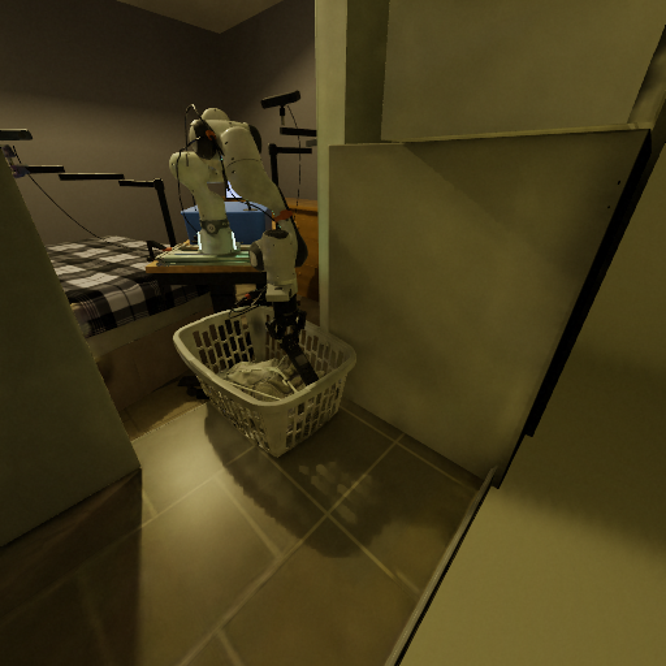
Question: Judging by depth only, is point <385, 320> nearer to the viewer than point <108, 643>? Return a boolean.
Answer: false

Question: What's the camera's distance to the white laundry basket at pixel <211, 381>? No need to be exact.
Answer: 81 cm

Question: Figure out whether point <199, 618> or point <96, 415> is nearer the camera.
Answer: point <199, 618>

